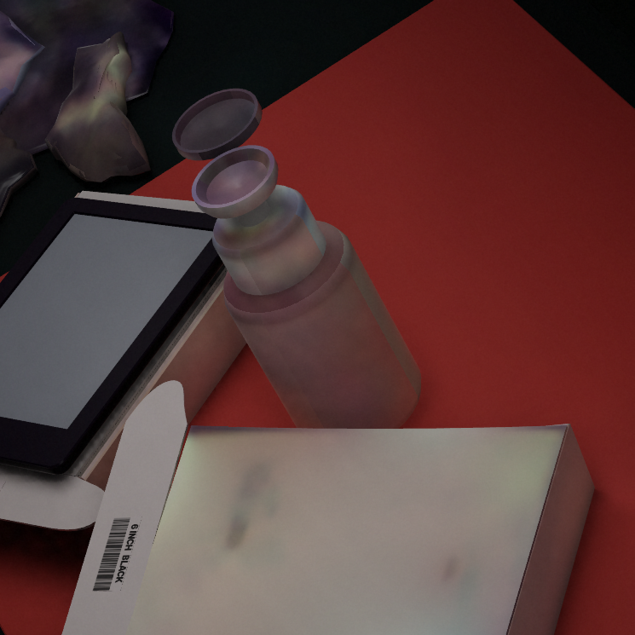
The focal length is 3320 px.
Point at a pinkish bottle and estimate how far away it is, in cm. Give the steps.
Position in the image: (354, 383)
Endpoints: (266, 376), (385, 308)
Span in pixels = √((385 - 266)² + (376 - 308)²) = 137 px
Real span ≈ 5.8 cm
Depth = focal length · real span / span in pixels = 3320 · 5.8 / 137 = 140.6 cm
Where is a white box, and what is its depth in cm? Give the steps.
Position in the image: (297, 591)
Endpoints: (86, 554), (561, 606)
Span in pixels = √((561 - 86)² + (606 - 554)²) = 478 px
Real span ≈ 20.3 cm
Depth = focal length · real span / span in pixels = 3320 · 20.3 / 478 = 141.0 cm
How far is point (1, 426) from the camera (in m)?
1.487
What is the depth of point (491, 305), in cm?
146.9
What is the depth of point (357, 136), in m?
1.602
